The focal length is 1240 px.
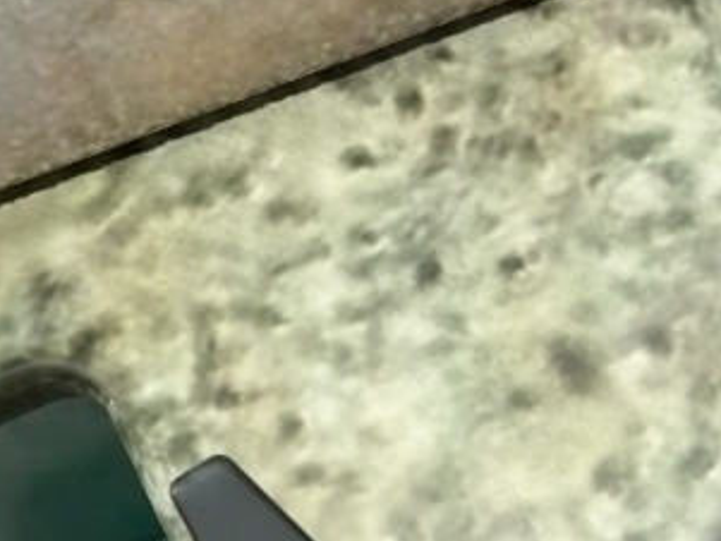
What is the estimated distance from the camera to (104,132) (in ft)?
0.95

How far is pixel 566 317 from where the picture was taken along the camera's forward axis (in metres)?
0.27

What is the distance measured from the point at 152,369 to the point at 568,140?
0.11 meters

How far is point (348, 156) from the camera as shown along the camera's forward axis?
0.971 feet

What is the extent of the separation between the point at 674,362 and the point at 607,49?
84 mm

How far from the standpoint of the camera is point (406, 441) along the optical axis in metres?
0.26

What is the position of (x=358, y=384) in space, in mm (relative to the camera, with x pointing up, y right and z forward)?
(-25, 0, 270)

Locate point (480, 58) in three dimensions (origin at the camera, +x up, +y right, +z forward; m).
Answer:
(0.052, 0.030, 0.306)

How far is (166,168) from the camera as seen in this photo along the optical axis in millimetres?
299

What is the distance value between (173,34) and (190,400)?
0.08 metres

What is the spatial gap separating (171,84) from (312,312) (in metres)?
0.06

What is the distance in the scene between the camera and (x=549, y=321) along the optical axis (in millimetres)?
273

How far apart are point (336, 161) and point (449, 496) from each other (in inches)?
3.39

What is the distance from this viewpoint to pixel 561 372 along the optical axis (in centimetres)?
26.7

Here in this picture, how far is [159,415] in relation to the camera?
0.27 metres

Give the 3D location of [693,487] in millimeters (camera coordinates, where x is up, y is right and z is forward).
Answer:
(-45, 69, 253)

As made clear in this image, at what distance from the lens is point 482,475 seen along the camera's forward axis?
0.26 metres
